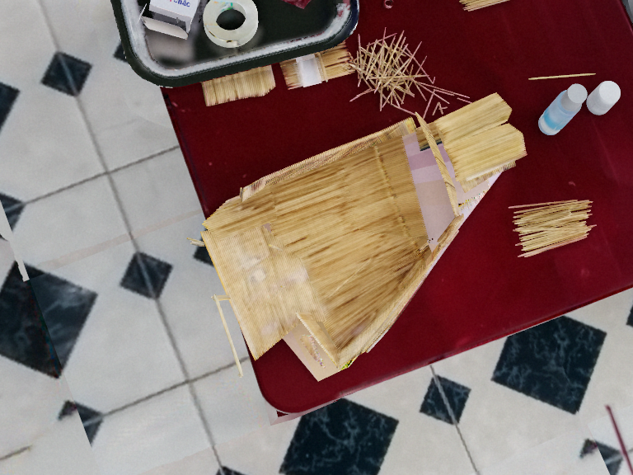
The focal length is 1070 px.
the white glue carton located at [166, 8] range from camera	943 mm
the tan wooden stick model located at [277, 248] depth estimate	892 mm
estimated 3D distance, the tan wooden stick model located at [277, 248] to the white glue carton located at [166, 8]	239 mm
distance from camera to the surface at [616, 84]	939 mm
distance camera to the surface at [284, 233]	919 mm
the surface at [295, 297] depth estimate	906 mm
